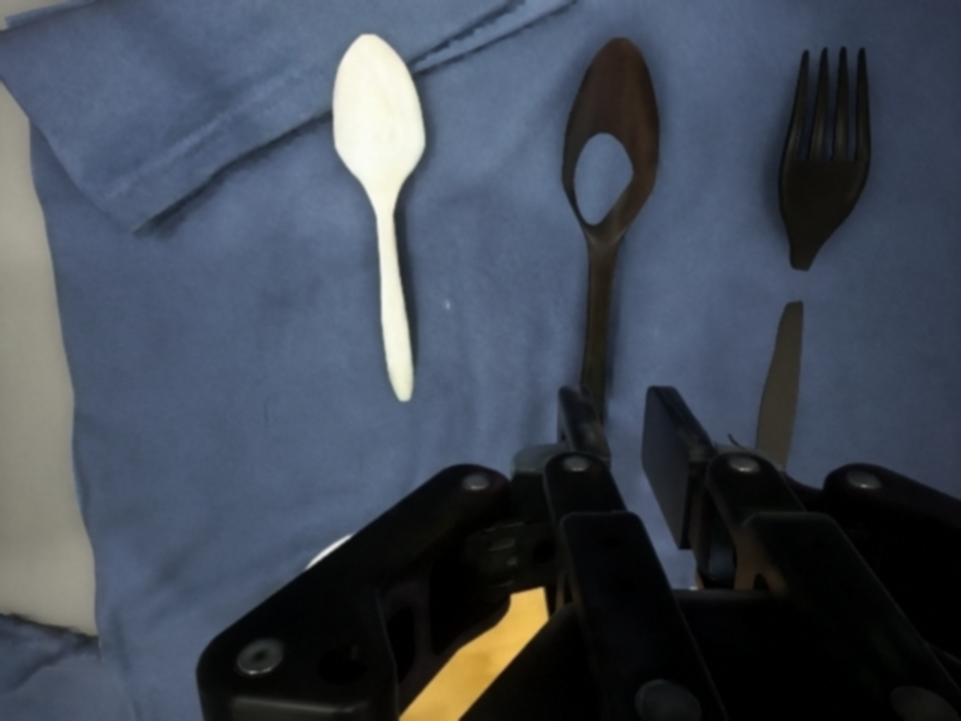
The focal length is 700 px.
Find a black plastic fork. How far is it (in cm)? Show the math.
Position in the image: (817, 199)
Edges: (782, 151), (869, 165)
Size in the image = sqrt((869 - 782)^2 + (165 - 151)^2) = 88 px
Real size: about 2.8 cm
Depth = focal length * real size / size in the image = 700 * 2.8 / 88 = 22.3 cm
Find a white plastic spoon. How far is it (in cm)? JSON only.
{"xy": [376, 90], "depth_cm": 24.0}
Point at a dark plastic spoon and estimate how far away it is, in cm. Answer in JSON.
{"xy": [626, 99], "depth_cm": 23.9}
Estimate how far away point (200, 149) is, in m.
0.260
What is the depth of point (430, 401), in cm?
29.7
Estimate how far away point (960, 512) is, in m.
0.109
